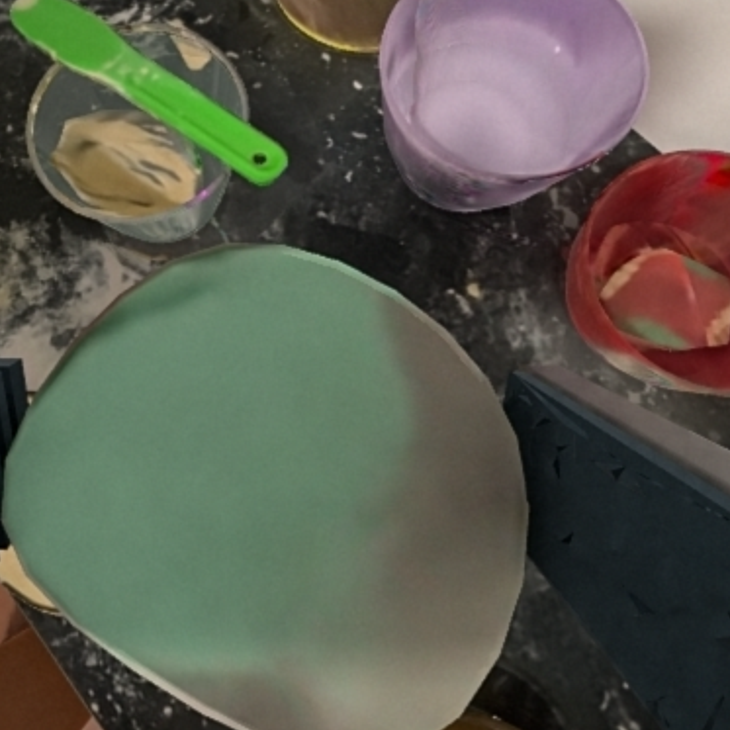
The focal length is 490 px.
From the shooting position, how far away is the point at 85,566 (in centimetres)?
5.4

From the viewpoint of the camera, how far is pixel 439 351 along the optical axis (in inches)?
2.78

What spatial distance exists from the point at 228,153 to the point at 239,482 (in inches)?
6.99

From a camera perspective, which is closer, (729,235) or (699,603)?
(699,603)

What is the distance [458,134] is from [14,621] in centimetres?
83.6

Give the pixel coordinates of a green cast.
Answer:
(228, 476)

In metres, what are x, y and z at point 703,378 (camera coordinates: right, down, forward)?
(0.147, 0.009, 0.271)

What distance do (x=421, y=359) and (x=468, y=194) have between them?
0.600 ft

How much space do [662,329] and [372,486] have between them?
224 millimetres

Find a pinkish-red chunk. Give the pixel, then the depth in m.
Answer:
(664, 300), 0.249 m

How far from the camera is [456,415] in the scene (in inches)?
2.72

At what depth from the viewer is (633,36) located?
0.24 meters

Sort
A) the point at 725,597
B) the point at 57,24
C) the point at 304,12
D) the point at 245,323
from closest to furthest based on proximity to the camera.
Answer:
the point at 725,597 → the point at 245,323 → the point at 57,24 → the point at 304,12

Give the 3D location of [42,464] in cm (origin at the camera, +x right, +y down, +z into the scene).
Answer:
(-4.3, 1.3, 5.5)

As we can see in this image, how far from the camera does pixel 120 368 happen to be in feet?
0.20

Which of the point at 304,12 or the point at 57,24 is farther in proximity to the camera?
the point at 304,12

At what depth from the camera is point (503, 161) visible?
275 millimetres

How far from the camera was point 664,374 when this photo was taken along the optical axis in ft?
0.76

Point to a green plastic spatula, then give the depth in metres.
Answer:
[114, 59], 0.198 metres

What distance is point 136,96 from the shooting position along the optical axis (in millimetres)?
196
